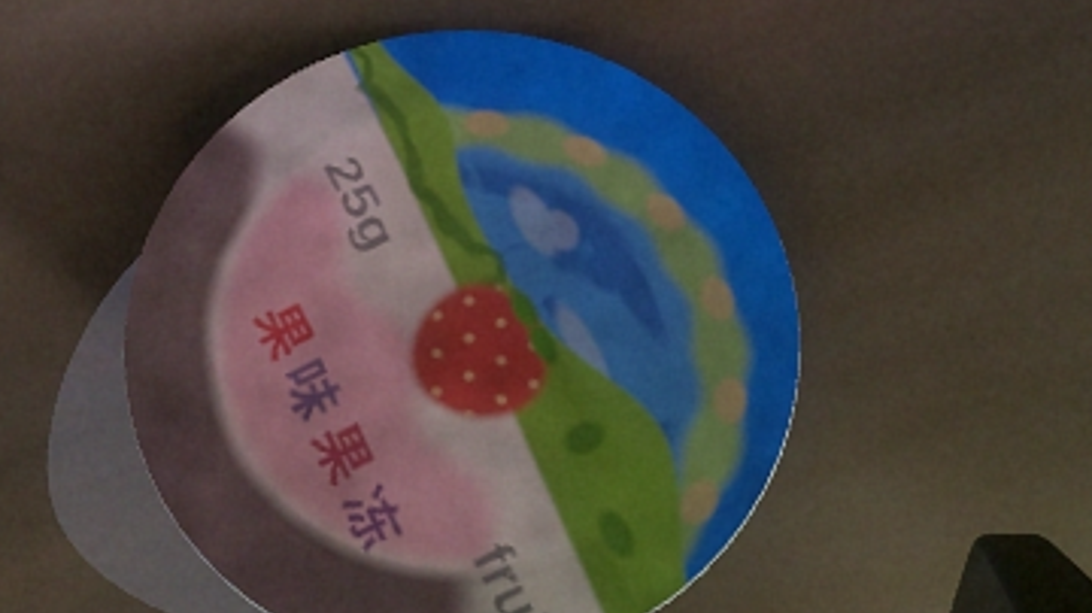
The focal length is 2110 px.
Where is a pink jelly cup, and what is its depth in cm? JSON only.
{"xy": [471, 241], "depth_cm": 15.7}
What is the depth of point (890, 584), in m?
0.207
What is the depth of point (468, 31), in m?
0.165
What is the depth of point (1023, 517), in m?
0.199
